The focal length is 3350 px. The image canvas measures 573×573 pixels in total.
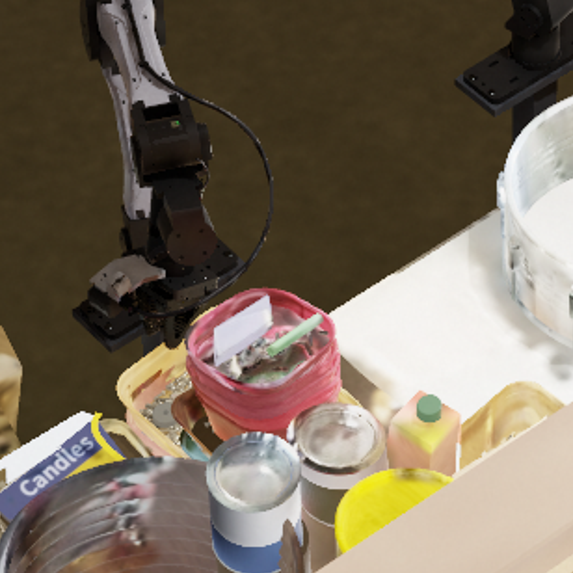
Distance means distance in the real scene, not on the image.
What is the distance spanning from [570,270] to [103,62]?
60.2 cm

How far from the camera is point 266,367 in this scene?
3.582 metres

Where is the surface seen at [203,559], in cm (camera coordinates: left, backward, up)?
(8.9, -362.2, -29.3)

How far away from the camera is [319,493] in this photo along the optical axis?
11.581 ft

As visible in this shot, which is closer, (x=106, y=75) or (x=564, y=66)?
(x=106, y=75)

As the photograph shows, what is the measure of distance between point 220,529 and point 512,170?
77.6cm

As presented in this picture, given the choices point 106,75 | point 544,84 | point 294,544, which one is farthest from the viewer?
point 544,84

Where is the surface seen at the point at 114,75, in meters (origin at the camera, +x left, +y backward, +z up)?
(0.202, -3.935, 0.247)

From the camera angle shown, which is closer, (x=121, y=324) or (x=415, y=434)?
(x=415, y=434)

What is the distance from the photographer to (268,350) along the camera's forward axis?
3.572 meters

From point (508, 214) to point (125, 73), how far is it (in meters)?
0.537

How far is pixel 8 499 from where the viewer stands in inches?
144.74

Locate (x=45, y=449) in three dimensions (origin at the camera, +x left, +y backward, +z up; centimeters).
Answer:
(26.6, -372.0, -18.0)

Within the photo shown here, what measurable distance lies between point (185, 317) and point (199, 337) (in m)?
0.238

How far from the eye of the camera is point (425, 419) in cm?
355.8

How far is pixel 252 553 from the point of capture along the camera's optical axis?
3491mm

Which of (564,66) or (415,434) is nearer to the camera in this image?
(415,434)

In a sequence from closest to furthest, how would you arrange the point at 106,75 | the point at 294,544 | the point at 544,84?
1. the point at 294,544
2. the point at 106,75
3. the point at 544,84

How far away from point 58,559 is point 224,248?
0.700 m

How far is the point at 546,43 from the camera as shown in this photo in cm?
433.0

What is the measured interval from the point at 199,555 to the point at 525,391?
0.480m

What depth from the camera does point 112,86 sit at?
12.938 ft

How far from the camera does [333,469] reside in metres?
3.484
